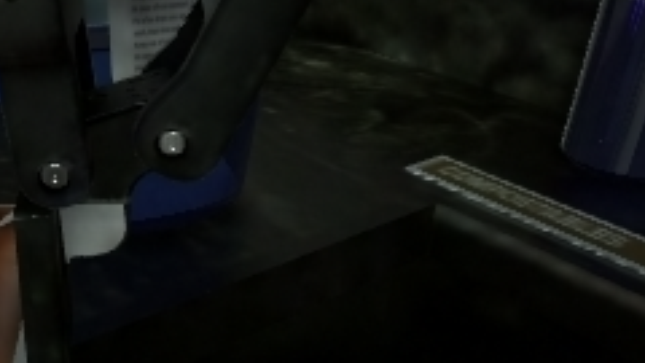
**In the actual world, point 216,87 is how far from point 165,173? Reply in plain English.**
From point 216,87 to point 165,173 it is 1.6 cm.

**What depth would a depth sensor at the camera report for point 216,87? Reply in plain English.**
The camera sees point 216,87 at a depth of 12.0 cm.

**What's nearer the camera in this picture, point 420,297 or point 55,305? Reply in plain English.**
Comparing point 420,297 with point 55,305, the nearer to the camera is point 55,305.

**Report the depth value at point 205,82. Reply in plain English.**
Point 205,82 has a depth from the camera of 11.9 cm.

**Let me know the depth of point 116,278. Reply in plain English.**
The distance from the camera to point 116,278 is 28.2 cm.

